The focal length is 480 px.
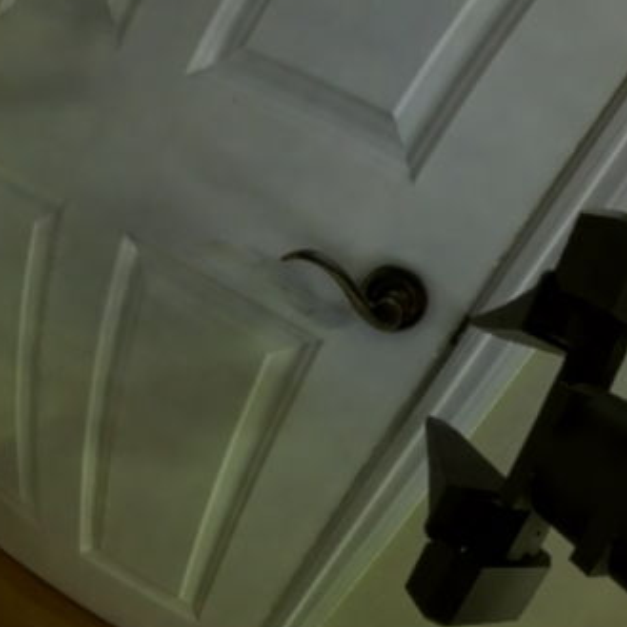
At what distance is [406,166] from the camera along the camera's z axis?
1.355 ft

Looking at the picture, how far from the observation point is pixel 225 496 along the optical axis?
0.596 meters

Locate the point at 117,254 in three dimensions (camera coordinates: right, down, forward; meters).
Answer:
(-0.222, -0.072, 0.518)

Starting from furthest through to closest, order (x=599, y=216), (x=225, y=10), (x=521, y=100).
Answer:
(x=225, y=10) → (x=521, y=100) → (x=599, y=216)

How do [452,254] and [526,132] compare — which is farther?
[452,254]

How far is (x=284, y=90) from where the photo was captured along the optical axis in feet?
1.396

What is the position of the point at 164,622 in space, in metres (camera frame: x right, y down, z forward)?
(-0.313, 0.546, 0.750)

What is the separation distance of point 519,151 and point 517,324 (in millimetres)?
261

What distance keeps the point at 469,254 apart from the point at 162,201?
0.309 meters

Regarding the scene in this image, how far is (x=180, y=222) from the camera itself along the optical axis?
0.484 meters

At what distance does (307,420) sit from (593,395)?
39.0cm

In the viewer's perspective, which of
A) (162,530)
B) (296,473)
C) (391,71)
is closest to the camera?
(391,71)

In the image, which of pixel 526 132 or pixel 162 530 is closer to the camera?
pixel 526 132

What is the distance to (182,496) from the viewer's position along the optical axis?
60.9cm

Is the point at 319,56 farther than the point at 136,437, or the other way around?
the point at 136,437

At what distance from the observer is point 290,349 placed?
502mm

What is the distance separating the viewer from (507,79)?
359mm

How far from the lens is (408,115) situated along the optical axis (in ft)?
1.309

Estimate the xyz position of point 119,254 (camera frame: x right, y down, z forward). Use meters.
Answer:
(-0.219, -0.072, 0.517)

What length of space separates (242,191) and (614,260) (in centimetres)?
36.8

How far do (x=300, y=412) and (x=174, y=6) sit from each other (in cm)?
45.1

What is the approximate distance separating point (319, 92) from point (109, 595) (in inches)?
35.30

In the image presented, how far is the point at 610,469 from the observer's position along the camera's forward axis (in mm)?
119
